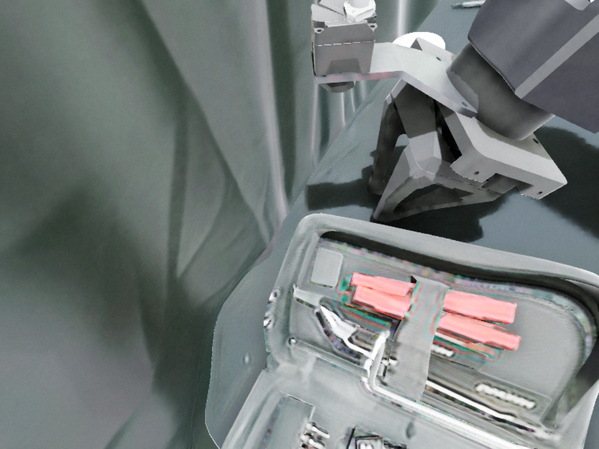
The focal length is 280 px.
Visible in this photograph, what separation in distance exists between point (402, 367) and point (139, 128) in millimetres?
184

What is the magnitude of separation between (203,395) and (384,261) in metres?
0.190

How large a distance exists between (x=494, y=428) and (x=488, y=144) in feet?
0.469

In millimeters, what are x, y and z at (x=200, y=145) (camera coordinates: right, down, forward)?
(-54, -43, 153)

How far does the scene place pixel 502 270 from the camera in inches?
5.43

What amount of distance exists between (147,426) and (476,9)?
1.802 ft

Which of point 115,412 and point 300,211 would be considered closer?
point 115,412

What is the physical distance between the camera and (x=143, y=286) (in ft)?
0.545

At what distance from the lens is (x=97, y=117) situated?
4.62 inches

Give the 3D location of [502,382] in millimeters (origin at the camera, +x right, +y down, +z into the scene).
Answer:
(105, 82, 147)

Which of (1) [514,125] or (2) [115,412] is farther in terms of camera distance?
(2) [115,412]

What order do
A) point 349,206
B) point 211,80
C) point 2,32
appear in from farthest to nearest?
point 349,206 > point 211,80 > point 2,32

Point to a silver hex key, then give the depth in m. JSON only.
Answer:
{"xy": [445, 419], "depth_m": 0.151}

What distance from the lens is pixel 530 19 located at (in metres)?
0.108

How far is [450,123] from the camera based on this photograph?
0.443ft

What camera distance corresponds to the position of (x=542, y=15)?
105 millimetres

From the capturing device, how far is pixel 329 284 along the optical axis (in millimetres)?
182

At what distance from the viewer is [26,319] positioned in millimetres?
109
